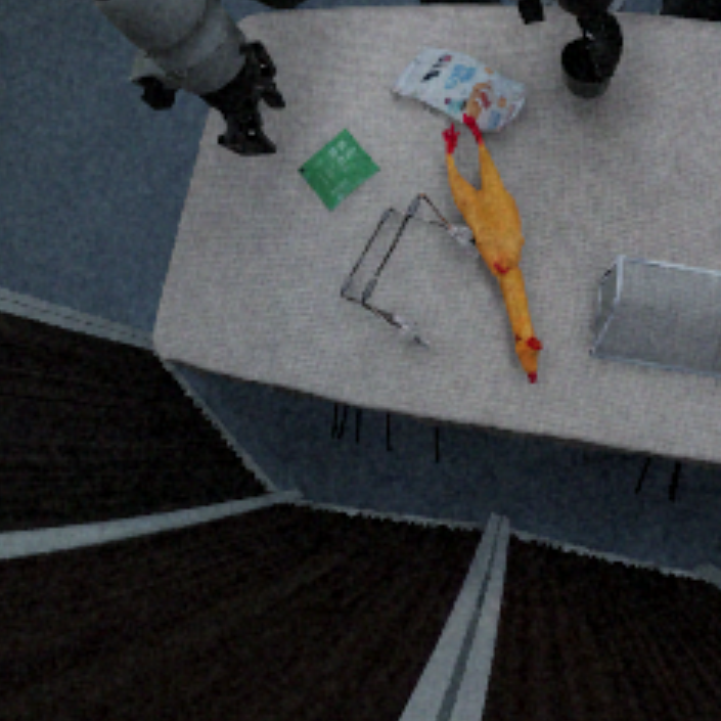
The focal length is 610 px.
Judging from the image, how far is the orange rubber chicken at x=501, y=210 from the white toy goal at x=676, y=308? (Unit: cm) Round it. Leave out the unit.
25
Which is further off, the green packet at x=339, y=179 or the orange rubber chicken at x=501, y=210?
green packet
As seen in the photo, which lies farther from the camera: the white toy goal at x=676, y=308 or the silver wire stand at x=412, y=329?
silver wire stand
What's the distance from my viewpoint to the white snack bag at x=483, y=84? (Unit: cm) Round it. Leave out the unit.
78
Please tell me the depth of pixel x=99, y=351 as seen from the camera. (Unit: cm) Round it. Leave out the unit.
131
From the camera's point of view, is pixel x=296, y=23 or pixel x=13, y=630 farther away?
pixel x=296, y=23
